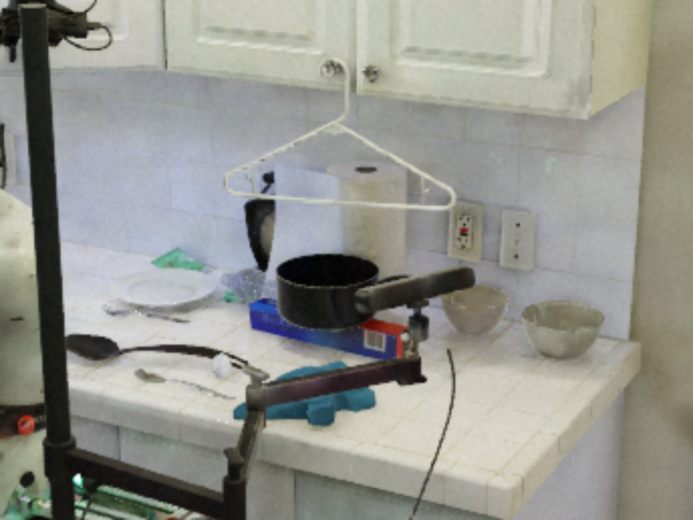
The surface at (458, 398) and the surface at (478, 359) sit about 0.17 m from each other.
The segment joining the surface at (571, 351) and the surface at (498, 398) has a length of 0.20 m.
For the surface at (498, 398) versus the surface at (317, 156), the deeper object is the surface at (317, 156).
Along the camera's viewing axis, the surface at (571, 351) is 2.42 m out.
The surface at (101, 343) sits 2.48 m from the camera.
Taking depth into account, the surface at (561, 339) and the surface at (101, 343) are 0.81 m apart.
